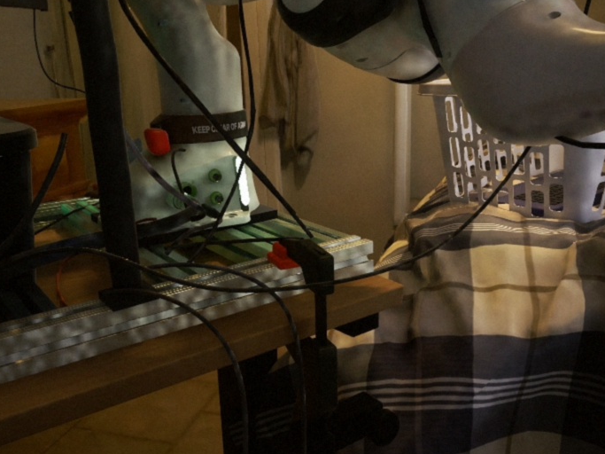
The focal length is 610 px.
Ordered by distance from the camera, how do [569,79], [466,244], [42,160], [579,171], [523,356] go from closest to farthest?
[569,79], [523,356], [466,244], [579,171], [42,160]

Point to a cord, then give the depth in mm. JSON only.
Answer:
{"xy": [245, 429], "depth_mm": 548}

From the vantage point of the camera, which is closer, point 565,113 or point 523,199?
point 565,113

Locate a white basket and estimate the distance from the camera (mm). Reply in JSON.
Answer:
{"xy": [584, 173], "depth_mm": 959}

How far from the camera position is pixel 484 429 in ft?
2.50

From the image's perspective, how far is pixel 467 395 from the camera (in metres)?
0.75

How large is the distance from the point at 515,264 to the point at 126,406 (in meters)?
1.35

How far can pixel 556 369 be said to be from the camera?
770 mm

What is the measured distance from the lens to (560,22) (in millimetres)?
425

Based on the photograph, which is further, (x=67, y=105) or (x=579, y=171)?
(x=67, y=105)

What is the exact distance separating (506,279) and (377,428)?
0.951ft

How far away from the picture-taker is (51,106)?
1.78 meters

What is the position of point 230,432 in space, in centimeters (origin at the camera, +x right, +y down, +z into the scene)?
(-11.3, 32.4, 96.3)

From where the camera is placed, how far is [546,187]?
1.00m

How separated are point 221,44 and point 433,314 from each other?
0.45m

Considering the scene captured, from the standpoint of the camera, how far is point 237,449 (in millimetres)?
965

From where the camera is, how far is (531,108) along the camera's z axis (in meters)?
0.43

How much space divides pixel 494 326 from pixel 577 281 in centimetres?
12.5

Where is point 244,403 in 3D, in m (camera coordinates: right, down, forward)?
(-0.053, 0.158, 0.548)
